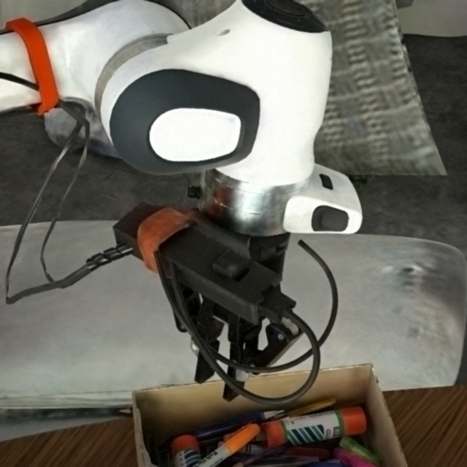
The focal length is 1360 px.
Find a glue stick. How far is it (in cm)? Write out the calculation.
Location: (300, 429)
Edge pixels: (267, 436), (343, 422)
Apparent size = sqrt((343 - 267)^2 + (436 - 422)^2) = 77 px
True size: about 7.6 cm
Depth = focal length * true size / apparent size = 1360 * 7.6 / 77 = 134.2 cm
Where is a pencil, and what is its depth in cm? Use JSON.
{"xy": [322, 405], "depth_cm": 131.2}
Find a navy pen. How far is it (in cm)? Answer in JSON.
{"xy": [206, 429], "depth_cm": 130.6}
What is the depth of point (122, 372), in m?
1.756
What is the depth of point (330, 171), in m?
1.125
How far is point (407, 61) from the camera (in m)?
2.222
